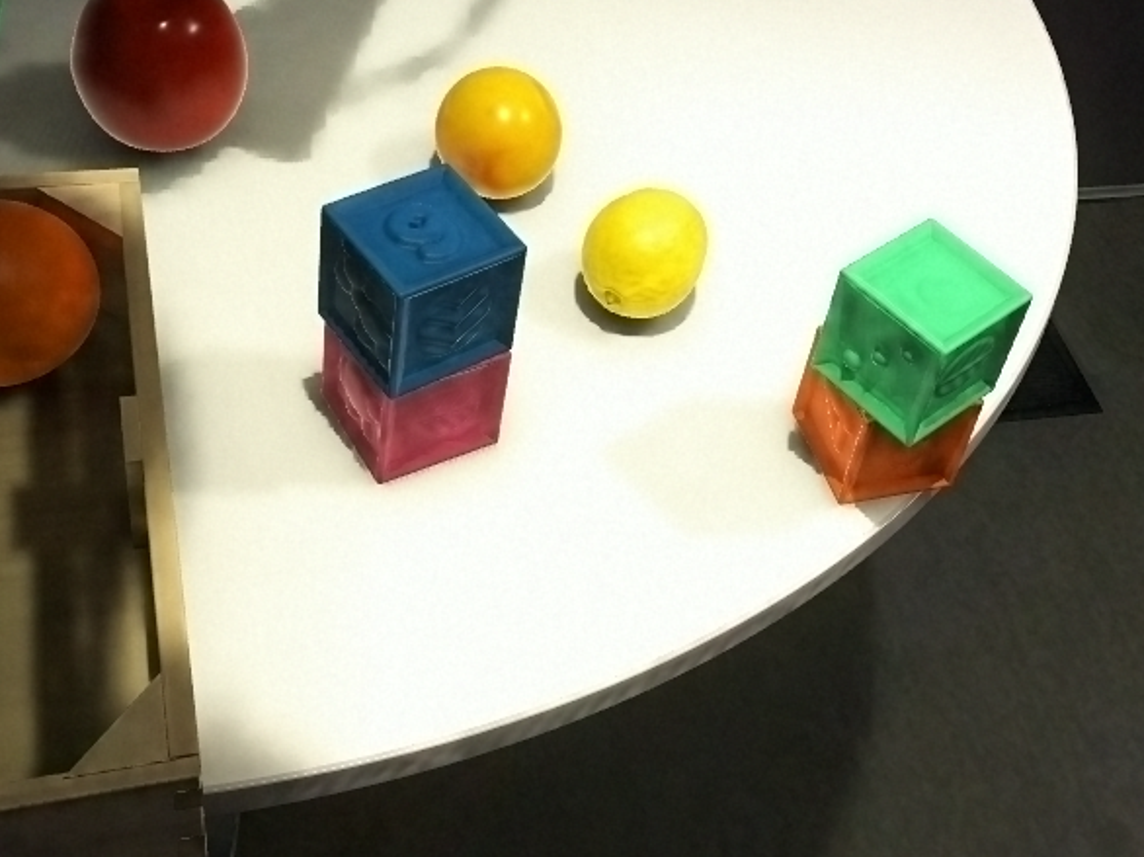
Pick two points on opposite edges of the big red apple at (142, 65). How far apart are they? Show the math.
Physical size: about 7.6 cm
Edge pixels: (76, 89), (241, 31)
Apparent size = sqrt((241 - 76)^2 + (89 - 31)^2) = 175 px
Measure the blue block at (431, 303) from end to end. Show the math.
Physical size: about 7.5 cm
Edge pixels: (381, 183), (460, 370)
Apparent size = sqrt((460 - 381)^2 + (370 - 183)^2) = 203 px
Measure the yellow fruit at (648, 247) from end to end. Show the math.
Physical size: about 5.9 cm
Edge pixels: (597, 299), (692, 204)
Apparent size = sqrt((692 - 597)^2 + (299 - 204)^2) = 134 px
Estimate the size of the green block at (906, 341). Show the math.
Physical size: about 7.5 cm
Edge pixels: (858, 405), (976, 251)
Apparent size = sqrt((976 - 858)^2 + (405 - 251)^2) = 194 px
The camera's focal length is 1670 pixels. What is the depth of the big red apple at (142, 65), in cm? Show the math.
Depth = focal length * physical size / apparent size = 1670 * 7.6 / 175 = 72.5 cm
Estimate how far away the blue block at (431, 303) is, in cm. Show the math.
Depth = focal length * physical size / apparent size = 1670 * 7.5 / 203 = 61.7 cm
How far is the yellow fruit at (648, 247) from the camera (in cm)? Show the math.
Depth = focal length * physical size / apparent size = 1670 * 5.9 / 134 = 73.5 cm
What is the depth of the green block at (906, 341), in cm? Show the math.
Depth = focal length * physical size / apparent size = 1670 * 7.5 / 194 = 64.6 cm
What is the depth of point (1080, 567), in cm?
169.7
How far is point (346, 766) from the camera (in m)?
0.561
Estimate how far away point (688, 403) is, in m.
0.712
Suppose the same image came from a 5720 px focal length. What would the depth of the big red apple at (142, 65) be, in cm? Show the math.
Depth = focal length * physical size / apparent size = 5720 * 7.6 / 175 = 248.4 cm
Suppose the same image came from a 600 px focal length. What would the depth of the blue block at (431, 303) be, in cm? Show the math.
Depth = focal length * physical size / apparent size = 600 * 7.5 / 203 = 22.2 cm
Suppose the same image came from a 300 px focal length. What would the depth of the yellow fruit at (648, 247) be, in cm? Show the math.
Depth = focal length * physical size / apparent size = 300 * 5.9 / 134 = 13.2 cm
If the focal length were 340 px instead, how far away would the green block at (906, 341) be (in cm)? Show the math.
Depth = focal length * physical size / apparent size = 340 * 7.5 / 194 = 13.1 cm
